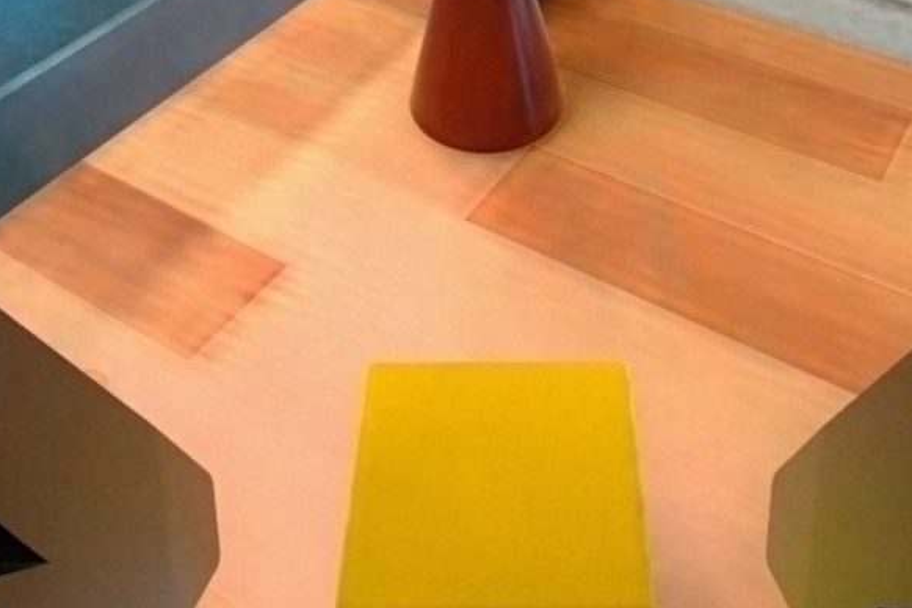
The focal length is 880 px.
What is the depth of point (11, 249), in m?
0.188
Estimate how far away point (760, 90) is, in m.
0.223
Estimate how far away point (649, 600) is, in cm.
7.8
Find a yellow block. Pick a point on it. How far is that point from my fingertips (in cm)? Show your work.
Where the fingertips would meet: at (492, 514), depth ~ 10.4 cm
Yellow block: at (469, 580), depth ~ 7.9 cm
Forward = object depth - fingertip depth = 7.9 - 10.4 = -2.5 cm
Right of the fingertips ~ -0.2 cm
Down from the fingertips ~ 0.0 cm
Distance = sqrt(forward**2 + right**2 + down**2) = sqrt((-2.5)**2 + (-0.2)**2 + 0.0**2) = 2.5 cm
